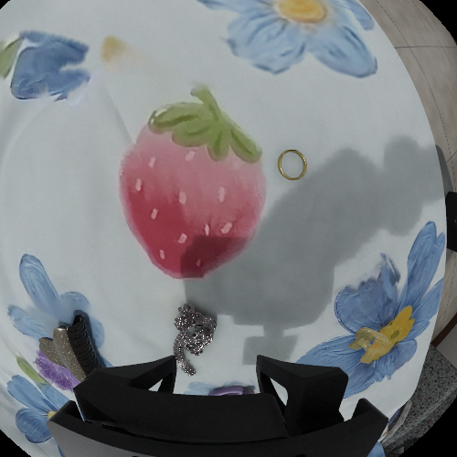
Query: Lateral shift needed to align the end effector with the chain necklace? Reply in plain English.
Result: The lateral move that lines the hand up with the chain necklace is 0.007 m to the left.
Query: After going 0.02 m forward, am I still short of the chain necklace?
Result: yes
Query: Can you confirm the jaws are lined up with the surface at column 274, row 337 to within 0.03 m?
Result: no
